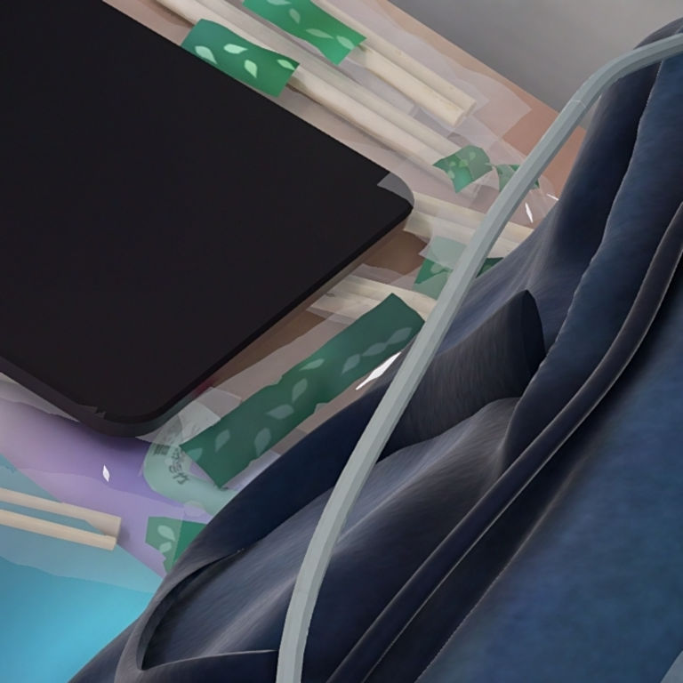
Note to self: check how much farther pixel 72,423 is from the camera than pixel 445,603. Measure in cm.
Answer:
I'd say 17.3 centimeters.
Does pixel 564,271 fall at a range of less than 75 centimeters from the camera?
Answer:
yes
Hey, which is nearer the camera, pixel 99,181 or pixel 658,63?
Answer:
That would be pixel 658,63.
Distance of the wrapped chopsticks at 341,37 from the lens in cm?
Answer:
58.6 centimeters or so.
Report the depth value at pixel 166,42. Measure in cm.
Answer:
Approximately 57.0 centimeters.
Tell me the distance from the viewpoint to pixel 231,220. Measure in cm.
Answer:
Its depth is about 54.1 centimeters.
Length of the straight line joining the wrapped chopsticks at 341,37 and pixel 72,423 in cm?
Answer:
Just about 12.9 centimeters.
